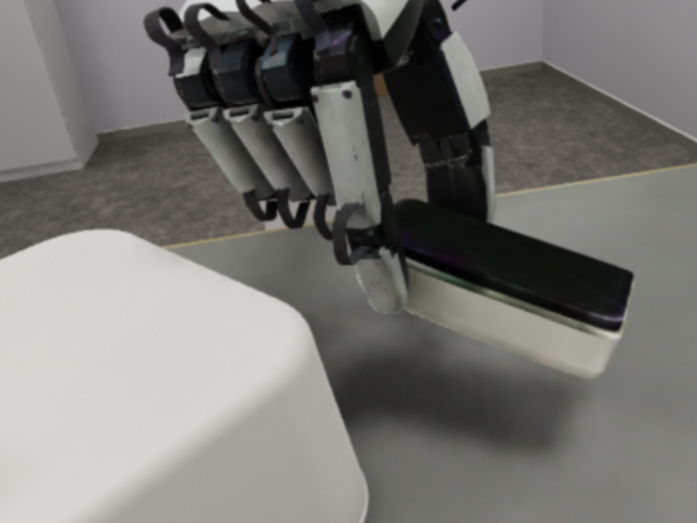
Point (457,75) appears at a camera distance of 30.3 cm.
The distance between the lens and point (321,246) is 50.0 cm.
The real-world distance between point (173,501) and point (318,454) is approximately 5.9 cm.
